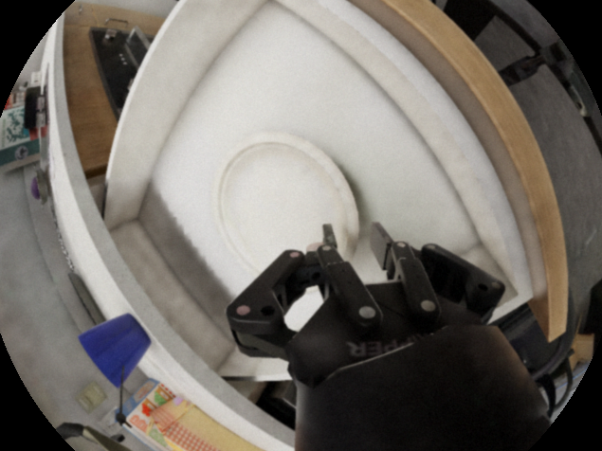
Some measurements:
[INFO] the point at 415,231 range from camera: 20.7cm
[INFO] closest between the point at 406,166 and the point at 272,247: the point at 406,166
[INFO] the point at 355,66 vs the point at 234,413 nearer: the point at 355,66
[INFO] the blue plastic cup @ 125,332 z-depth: 17.3cm
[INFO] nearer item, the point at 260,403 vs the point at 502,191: the point at 502,191
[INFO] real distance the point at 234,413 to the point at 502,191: 35.4cm
